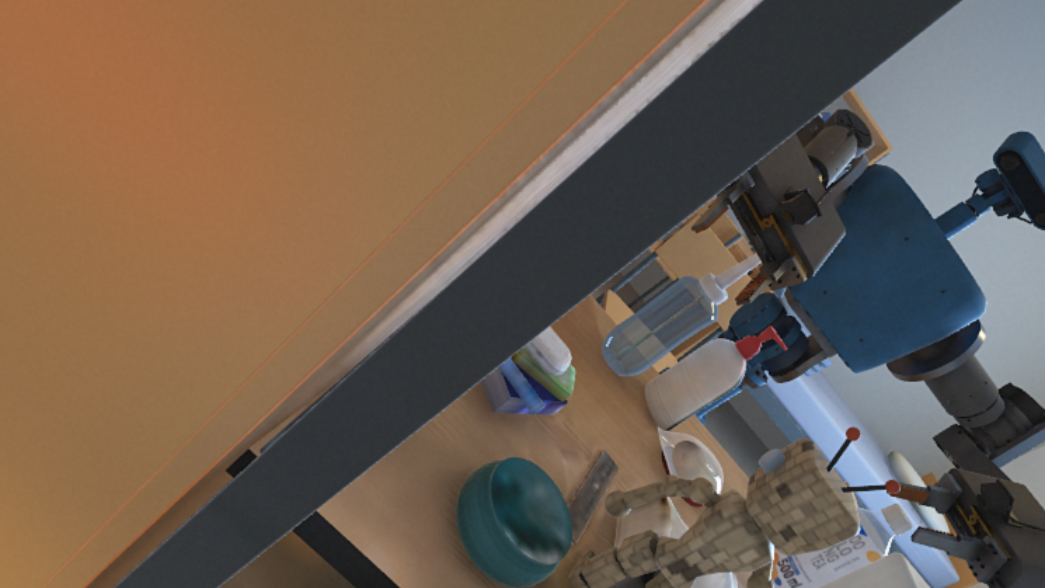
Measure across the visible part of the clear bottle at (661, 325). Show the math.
Actual span ≈ 15.4 cm
Endpoints: (608, 364), (705, 294)
Span in the image = √((705 − 608)² + (364 − 294)²) = 120 px
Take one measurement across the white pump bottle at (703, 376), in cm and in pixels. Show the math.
Actual span ≈ 13.9 cm
Endpoints: (650, 412), (738, 353)
Span in the image = √((738 − 650)² + (412 − 353)²) = 106 px
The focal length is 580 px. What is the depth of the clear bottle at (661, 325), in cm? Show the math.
Distance from the camera = focal length × actual span / span in the image = 580 × 15.4 / 120 = 74.4 cm
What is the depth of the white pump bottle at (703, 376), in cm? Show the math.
Distance from the camera = focal length × actual span / span in the image = 580 × 13.9 / 106 = 76.1 cm
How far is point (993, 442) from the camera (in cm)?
103.7
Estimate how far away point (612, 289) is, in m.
1.921
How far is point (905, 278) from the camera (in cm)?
91.0
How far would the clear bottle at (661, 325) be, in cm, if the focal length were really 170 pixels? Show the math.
Distance from the camera = focal length × actual span / span in the image = 170 × 15.4 / 120 = 21.8 cm
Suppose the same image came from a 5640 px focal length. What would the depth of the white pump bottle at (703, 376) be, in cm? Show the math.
Distance from the camera = focal length × actual span / span in the image = 5640 × 13.9 / 106 = 739.6 cm
